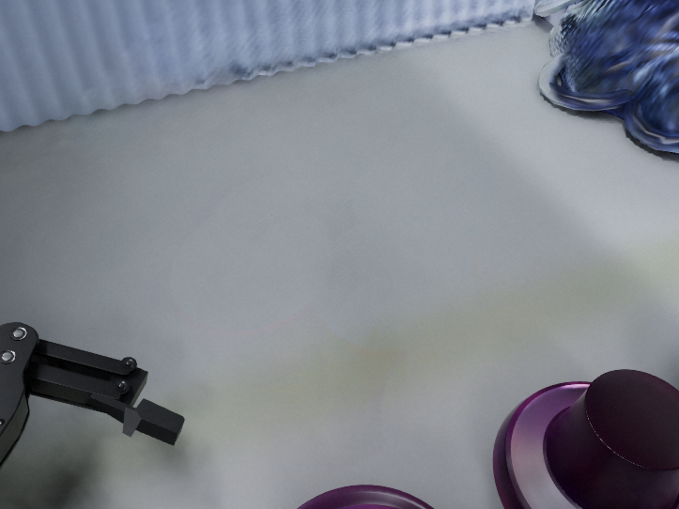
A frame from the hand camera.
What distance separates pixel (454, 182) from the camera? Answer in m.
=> ~0.424m
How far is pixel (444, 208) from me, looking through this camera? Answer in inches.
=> ~16.0in
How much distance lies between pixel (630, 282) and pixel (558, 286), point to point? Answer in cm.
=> ~4.4cm
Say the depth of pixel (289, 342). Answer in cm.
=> ~32.8cm
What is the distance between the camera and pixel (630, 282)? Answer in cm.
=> ~35.8cm
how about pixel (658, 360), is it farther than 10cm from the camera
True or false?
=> True
